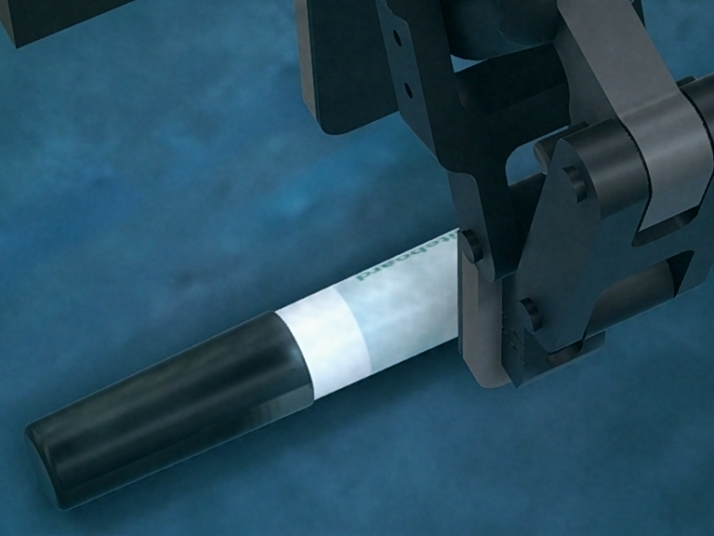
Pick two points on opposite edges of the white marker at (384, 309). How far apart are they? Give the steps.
Physical size ~ 1.5 cm
Edge pixels: (366, 269), (407, 358)
Size in the image = sqrt((407 - 366)**2 + (358 - 269)**2) = 98 px
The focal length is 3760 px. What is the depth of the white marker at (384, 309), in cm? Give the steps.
Depth = focal length * physical size / size in the image = 3760 * 1.5 / 98 = 57.6 cm
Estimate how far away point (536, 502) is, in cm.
59.0
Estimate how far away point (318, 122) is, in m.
0.602
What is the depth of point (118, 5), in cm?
43.5
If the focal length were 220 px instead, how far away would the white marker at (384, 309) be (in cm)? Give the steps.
Depth = focal length * physical size / size in the image = 220 * 1.5 / 98 = 3.4 cm
